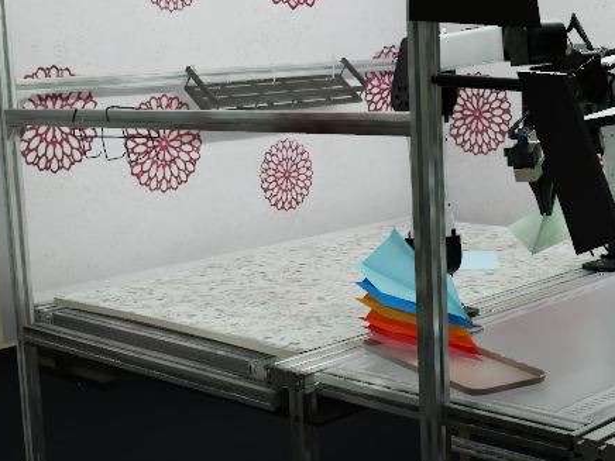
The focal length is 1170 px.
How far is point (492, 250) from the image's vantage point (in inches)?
101.62

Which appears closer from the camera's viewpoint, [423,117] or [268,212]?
[423,117]

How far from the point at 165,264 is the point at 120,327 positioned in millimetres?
451

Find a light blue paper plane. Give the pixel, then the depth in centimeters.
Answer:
[398, 278], 178.2 centimeters

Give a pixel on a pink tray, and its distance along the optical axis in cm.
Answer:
(467, 377), 162.0 cm

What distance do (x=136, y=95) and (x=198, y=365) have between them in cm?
75.6

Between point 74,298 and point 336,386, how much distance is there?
796 millimetres

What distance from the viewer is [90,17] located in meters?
2.371

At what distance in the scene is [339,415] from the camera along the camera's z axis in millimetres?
1751

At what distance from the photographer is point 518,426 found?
1440 mm

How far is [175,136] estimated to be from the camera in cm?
255.3

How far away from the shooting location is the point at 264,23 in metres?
2.696

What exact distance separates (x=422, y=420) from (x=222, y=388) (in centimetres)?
43.1

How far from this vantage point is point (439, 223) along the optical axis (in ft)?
4.897

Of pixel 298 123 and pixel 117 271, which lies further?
pixel 117 271

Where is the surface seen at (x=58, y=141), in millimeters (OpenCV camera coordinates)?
(-496, -177, 2347)

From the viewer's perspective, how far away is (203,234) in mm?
2634

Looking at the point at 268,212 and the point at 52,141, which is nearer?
the point at 52,141

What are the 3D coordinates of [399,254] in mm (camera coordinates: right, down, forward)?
(141, 37, 1793)
